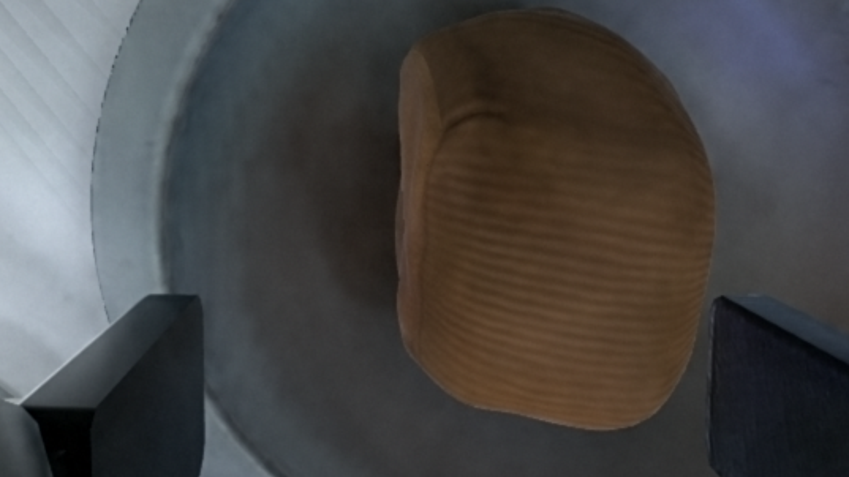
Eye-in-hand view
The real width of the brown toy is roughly 0.055 metres.
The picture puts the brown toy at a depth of 0.130 metres.
